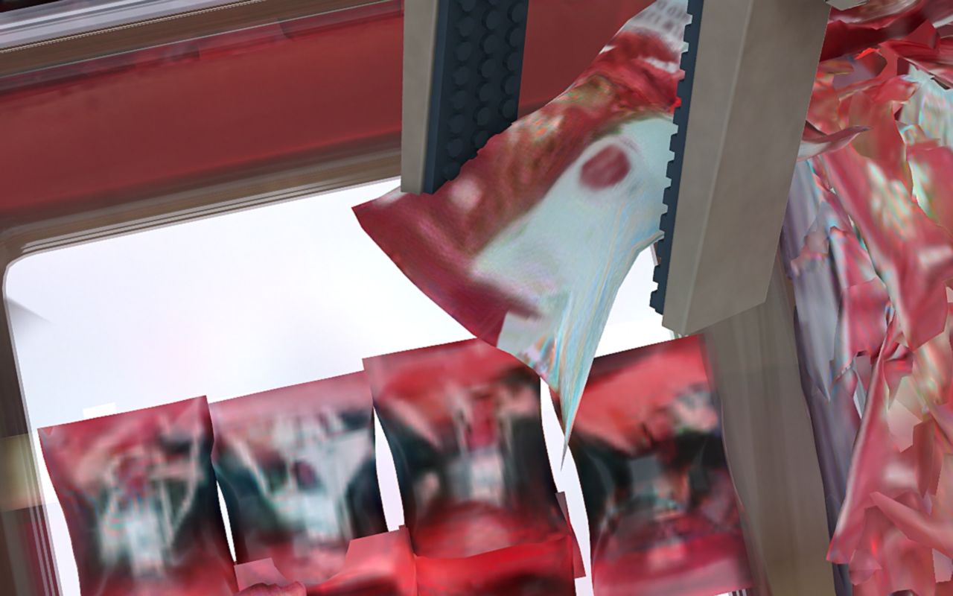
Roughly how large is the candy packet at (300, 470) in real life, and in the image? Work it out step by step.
Real span ≈ 4.8 cm
Endpoints: (283, 386), (323, 581)
Apparent span = √((323 - 283)² + (581 - 386)²) = 199 px
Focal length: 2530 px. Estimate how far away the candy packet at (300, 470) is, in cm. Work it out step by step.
Distance from the camera = focal length · real span / apparent span = 2530 · 4.8 / 199 = 61.0 cm
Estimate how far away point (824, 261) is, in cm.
48.7
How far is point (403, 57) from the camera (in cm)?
39.8
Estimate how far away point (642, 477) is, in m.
0.597
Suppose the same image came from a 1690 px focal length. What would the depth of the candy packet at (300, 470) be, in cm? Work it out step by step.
Distance from the camera = focal length · real span / apparent span = 1690 · 4.8 / 199 = 40.8 cm
